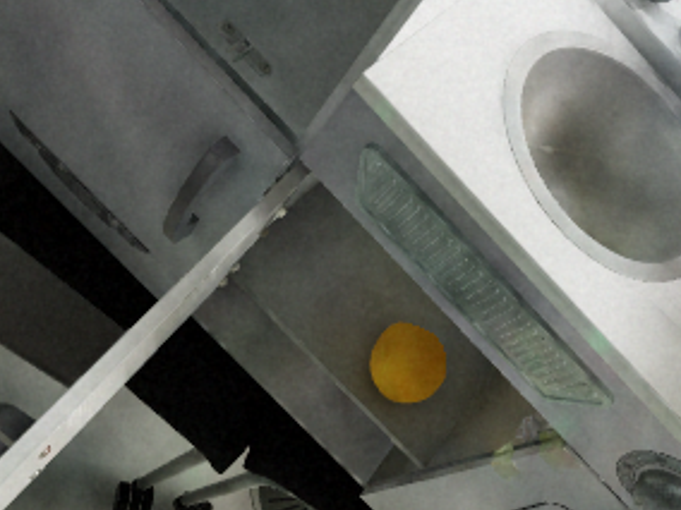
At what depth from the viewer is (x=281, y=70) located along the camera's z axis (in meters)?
0.439

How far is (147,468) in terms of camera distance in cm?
106.8

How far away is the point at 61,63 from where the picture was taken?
51.2 centimetres

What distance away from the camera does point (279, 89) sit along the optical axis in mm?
432

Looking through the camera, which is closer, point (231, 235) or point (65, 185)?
point (231, 235)

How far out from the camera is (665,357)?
1.181 ft

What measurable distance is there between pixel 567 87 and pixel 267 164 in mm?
198

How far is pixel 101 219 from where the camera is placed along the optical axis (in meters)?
0.619

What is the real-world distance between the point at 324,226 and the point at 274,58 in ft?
0.692

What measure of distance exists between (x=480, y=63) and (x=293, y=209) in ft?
0.883

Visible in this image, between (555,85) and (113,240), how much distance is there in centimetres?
39.7

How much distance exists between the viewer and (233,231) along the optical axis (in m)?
0.388

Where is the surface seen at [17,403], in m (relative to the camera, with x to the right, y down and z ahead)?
(-0.464, 0.216, 1.029)

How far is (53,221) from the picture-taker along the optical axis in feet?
2.301

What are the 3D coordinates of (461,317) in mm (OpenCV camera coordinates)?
(72, 38, 415)

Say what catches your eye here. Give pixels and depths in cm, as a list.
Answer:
- sink basin (636,187): 46.3 cm
- cabinet door (166,168): 51.0 cm

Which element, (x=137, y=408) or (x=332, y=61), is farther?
(x=137, y=408)
